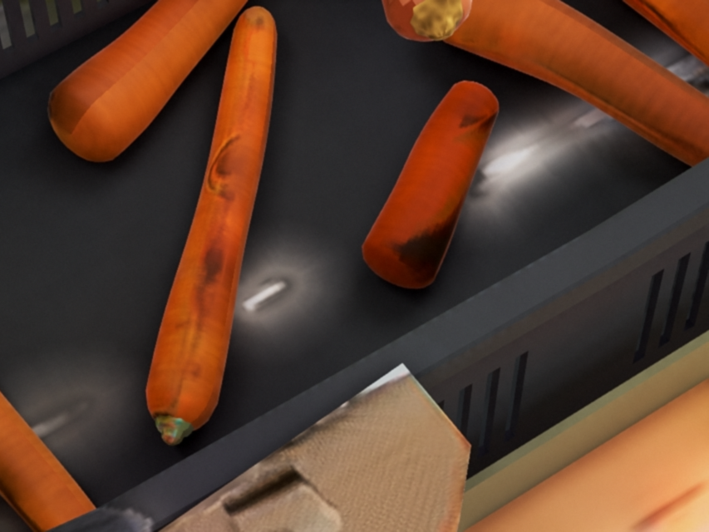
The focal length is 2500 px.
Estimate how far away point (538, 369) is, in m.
1.001
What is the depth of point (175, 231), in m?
1.214
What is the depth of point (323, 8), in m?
1.280
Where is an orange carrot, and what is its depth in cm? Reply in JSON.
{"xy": [113, 82], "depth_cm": 120.7}
